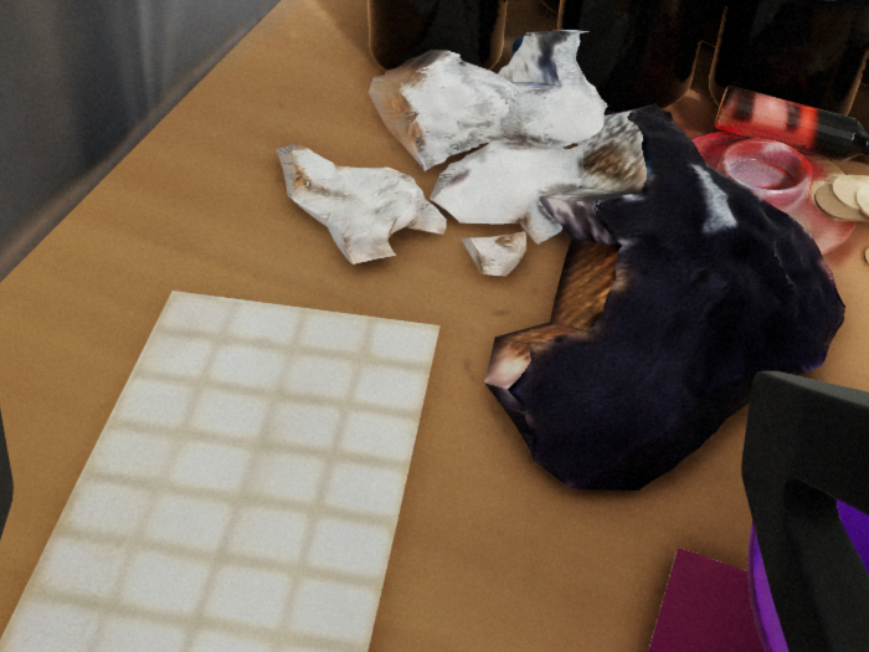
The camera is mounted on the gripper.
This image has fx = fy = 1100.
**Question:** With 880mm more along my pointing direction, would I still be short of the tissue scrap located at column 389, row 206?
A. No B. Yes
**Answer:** A

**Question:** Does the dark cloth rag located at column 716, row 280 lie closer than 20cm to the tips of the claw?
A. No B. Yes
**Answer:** A

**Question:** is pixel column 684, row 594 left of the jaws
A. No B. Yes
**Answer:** A

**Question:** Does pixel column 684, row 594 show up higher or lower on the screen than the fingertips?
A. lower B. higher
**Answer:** A

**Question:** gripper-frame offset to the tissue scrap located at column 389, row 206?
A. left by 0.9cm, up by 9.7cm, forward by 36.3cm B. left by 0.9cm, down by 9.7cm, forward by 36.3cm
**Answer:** B

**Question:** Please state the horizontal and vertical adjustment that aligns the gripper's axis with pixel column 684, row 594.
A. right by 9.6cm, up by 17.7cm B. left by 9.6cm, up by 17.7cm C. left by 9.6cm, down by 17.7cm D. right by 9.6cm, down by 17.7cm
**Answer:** D

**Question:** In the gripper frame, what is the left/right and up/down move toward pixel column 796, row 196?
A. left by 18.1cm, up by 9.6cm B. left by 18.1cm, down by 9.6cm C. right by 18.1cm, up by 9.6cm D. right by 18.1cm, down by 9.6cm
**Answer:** D

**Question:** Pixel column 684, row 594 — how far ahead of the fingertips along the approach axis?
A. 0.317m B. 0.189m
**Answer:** B

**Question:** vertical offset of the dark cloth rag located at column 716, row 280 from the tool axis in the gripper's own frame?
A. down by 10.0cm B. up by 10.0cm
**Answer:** A

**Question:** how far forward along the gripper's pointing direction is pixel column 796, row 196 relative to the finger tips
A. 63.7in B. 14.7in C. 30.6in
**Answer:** B

